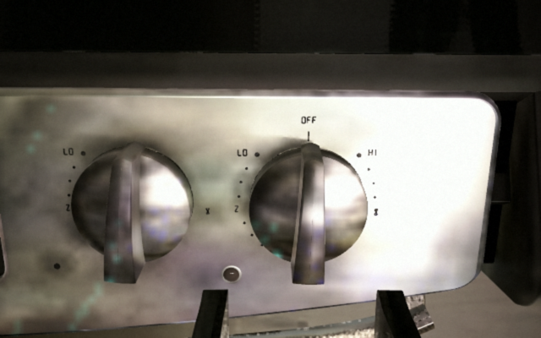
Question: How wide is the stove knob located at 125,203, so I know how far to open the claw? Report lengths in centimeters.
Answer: About 5.2 cm

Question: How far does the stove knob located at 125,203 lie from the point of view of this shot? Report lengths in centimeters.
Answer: About 24.2 cm

